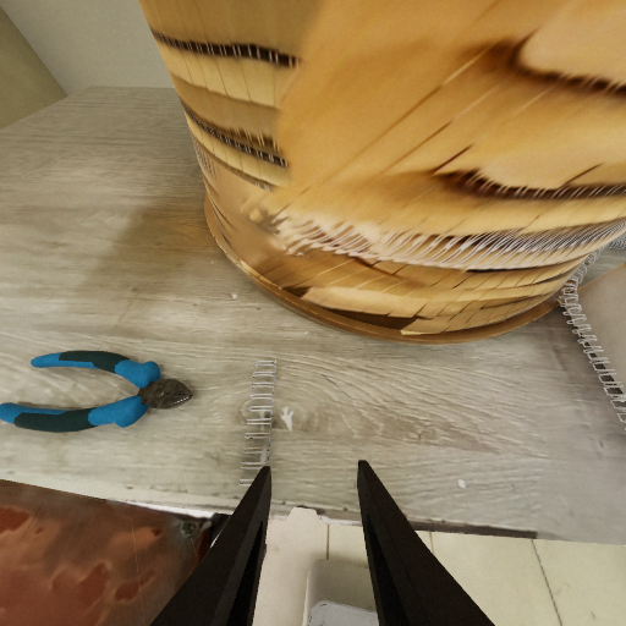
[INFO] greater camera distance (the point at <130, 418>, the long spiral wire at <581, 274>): the long spiral wire at <581, 274>
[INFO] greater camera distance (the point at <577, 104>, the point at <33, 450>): the point at <33, 450>
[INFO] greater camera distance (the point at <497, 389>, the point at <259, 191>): the point at <497, 389>
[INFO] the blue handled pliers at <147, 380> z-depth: 14.9cm
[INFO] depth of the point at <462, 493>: 12.9cm
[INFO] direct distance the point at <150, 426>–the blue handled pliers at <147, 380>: 3.4cm
